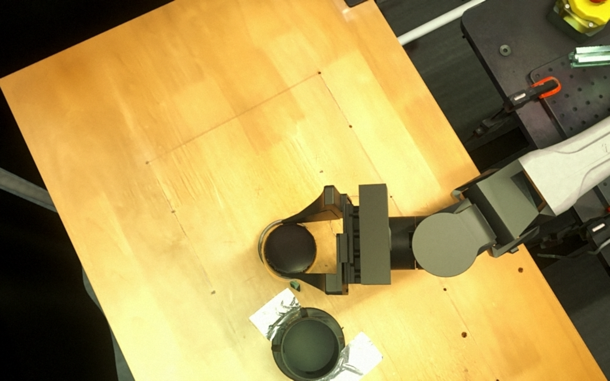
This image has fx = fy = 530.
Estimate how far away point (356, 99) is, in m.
0.85
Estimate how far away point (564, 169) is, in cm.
50.3
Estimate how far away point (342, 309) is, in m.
0.78
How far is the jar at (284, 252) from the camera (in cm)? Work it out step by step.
Physical span ≈ 6.9 cm
Opposite edges: (261, 252), (318, 252)
Span in pixels = 318 - 261 = 57 px
Distance from the camera = focal length · physical span / span in pixels = 530 · 6.9 / 57 = 64.2 cm
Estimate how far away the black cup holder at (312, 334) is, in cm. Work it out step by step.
Physical span ≈ 17.8 cm
Opposite edges: (255, 313), (362, 377)
Span in pixels = √((362 - 255)² + (377 - 313)²) = 125 px
Distance from the camera = focal length · physical span / span in pixels = 530 · 17.8 / 125 = 75.5 cm
